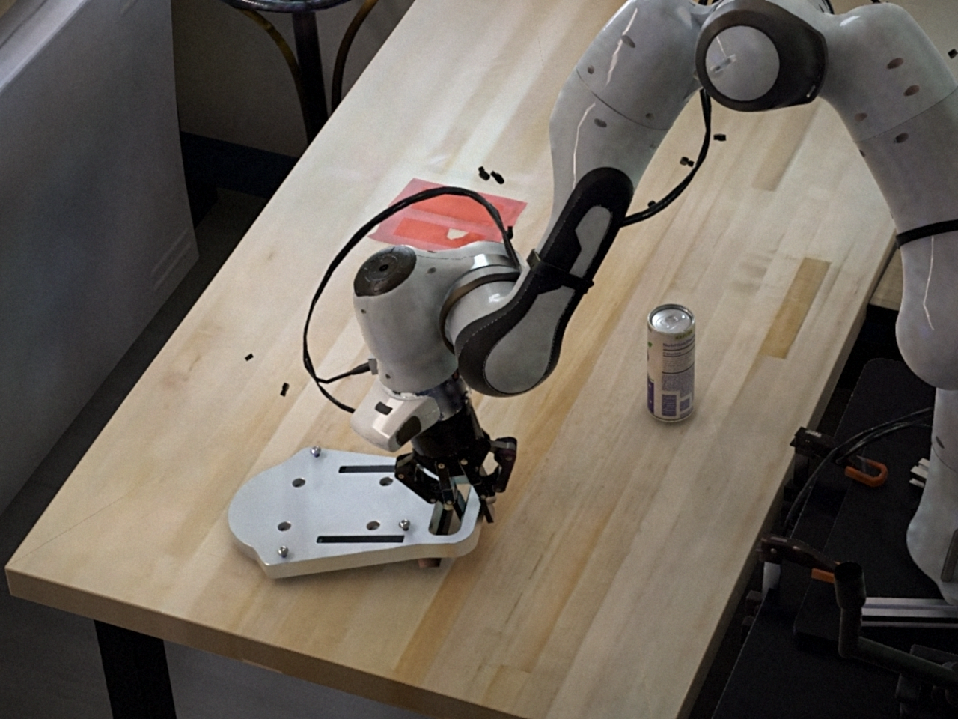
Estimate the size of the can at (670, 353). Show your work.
Real size ≈ 13.8 cm
Edges: (670, 421), (671, 303)
Size in pixels = sqrt((671 - 670)^2 + (421 - 303)^2) = 118 px
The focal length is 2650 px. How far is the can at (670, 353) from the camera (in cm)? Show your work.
Distance from the camera = focal length * real size / size in pixels = 2650 * 13.8 / 118 = 309.9 cm
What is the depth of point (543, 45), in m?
3.551
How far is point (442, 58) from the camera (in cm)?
353.8
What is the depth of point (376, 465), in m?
2.891
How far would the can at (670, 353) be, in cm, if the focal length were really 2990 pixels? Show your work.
Distance from the camera = focal length * real size / size in pixels = 2990 * 13.8 / 118 = 349.7 cm
